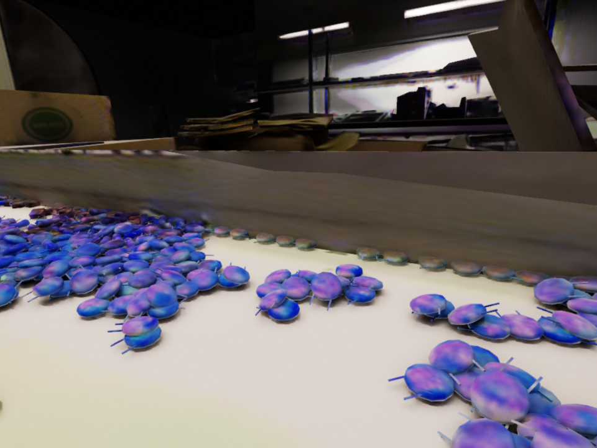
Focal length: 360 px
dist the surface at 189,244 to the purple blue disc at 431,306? 4.8 inches.
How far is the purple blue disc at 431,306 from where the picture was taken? 4.9 inches.
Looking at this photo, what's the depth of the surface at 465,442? 3.0 inches.
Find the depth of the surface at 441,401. 3.7 inches.
